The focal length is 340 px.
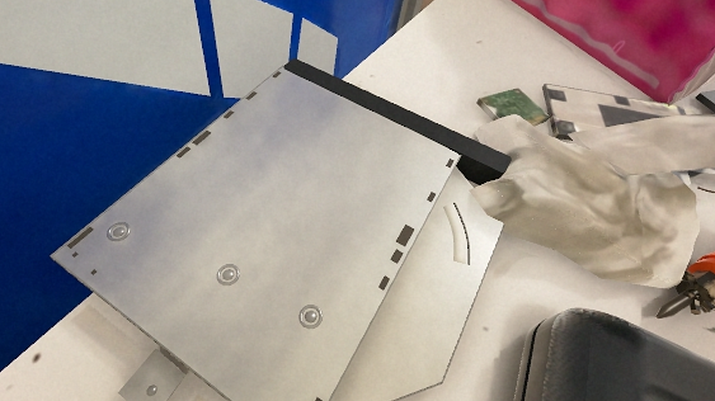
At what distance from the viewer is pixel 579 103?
0.196m

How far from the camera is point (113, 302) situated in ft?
0.325

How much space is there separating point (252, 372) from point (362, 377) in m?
0.033

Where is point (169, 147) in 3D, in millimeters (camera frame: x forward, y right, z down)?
(163, -93, -26)

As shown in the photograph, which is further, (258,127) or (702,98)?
(702,98)

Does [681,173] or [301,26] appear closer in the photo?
[681,173]

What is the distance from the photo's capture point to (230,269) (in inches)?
4.29

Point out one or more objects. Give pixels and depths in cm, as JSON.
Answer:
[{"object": "orange screwdriver", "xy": [713, 270], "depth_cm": 13.6}, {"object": "silver optical drive", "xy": [225, 250], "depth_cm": 11.2}]

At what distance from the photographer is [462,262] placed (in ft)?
0.422

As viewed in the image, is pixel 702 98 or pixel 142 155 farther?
pixel 702 98

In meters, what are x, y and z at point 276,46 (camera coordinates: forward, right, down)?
(0.190, -0.047, -0.088)

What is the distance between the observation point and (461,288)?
4.88 inches

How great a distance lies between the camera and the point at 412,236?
0.410 ft

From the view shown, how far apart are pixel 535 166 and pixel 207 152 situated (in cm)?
13.2

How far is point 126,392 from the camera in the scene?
92mm

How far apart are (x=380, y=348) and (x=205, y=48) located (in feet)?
0.477

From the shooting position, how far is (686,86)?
0.638 feet

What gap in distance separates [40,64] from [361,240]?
4.60 inches
